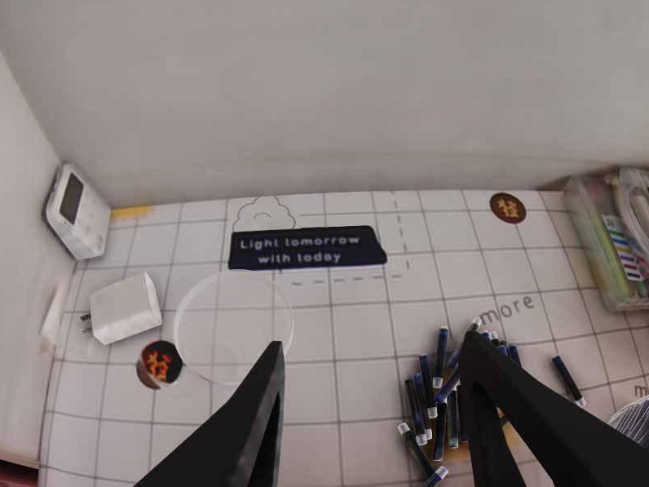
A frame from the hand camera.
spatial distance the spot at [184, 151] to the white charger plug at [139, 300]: 5 in
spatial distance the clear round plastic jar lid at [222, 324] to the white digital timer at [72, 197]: 8 in
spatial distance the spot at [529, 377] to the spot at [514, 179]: 14 in
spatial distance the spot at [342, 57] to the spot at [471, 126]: 5 in
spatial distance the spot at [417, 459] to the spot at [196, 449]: 9 in
